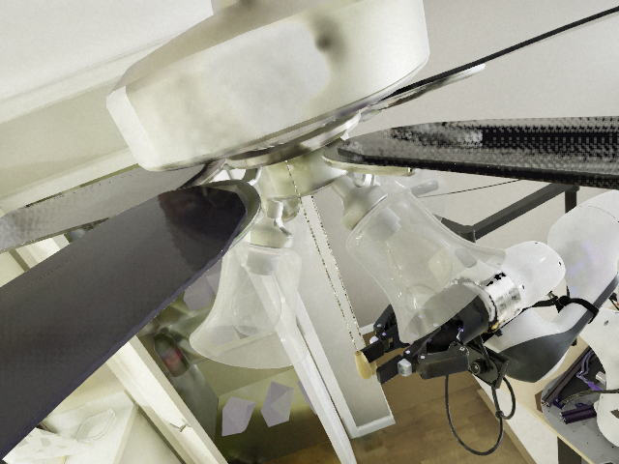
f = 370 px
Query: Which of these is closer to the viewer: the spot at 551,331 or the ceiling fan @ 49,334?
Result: The ceiling fan @ 49,334.
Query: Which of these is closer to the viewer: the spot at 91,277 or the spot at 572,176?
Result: The spot at 572,176.
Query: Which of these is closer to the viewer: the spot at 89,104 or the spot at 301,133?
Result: The spot at 301,133.
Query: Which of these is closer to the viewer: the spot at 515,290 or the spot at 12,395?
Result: The spot at 12,395.
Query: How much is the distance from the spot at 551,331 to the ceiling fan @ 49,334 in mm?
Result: 628 mm.
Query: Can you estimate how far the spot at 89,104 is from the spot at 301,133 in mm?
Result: 1410 mm.
